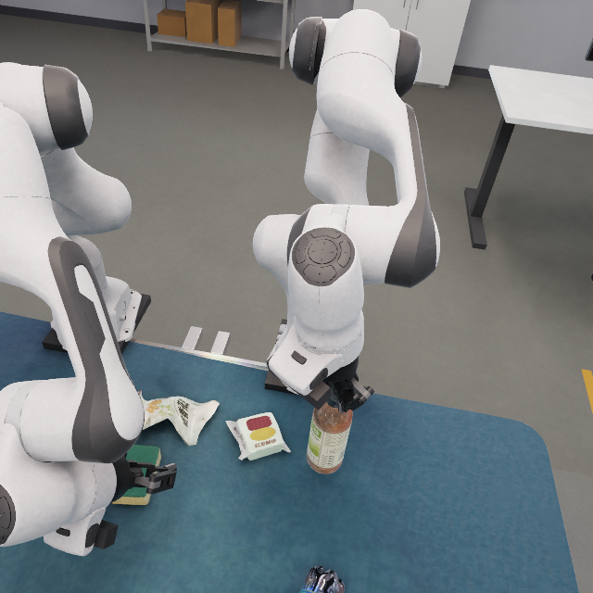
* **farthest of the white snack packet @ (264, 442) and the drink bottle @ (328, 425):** The white snack packet.
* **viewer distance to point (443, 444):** 108.5 centimeters.
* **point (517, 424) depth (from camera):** 113.5 centimeters.
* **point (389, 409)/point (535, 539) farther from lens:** Point (389, 409).
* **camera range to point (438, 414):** 114.0 centimeters.
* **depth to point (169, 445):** 103.6 centimeters.
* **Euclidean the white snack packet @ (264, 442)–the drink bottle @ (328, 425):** 22.1 centimeters.
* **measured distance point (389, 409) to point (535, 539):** 35.2 centimeters.
